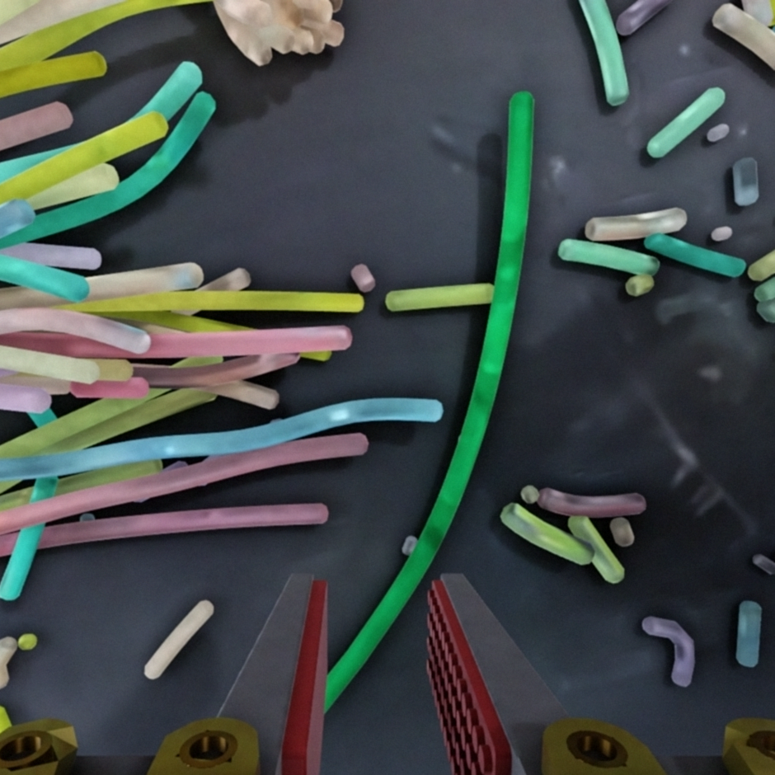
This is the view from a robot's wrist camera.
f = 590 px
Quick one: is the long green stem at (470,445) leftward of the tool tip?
No.
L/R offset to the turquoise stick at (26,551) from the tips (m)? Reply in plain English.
Close to 0.107 m to the left.
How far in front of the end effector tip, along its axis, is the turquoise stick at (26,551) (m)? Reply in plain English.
0.058 m or so.
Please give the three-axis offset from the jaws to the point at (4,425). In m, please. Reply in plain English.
Travel 0.121 m to the left, 0.036 m up and 0.076 m forward.
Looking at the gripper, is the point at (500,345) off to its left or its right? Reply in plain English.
That's right.
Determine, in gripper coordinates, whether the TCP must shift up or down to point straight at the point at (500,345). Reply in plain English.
To aim directly at the point at (500,345), the end effector must shift, in its own frame, up.
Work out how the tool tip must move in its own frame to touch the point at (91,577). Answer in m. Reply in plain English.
Measured from the fingertips in the gripper frame, the point at (91,577) lies 0.095 m to the left, 0.016 m down and 0.075 m forward.
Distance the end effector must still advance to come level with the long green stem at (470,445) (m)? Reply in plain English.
0.064 m from the fingertips.
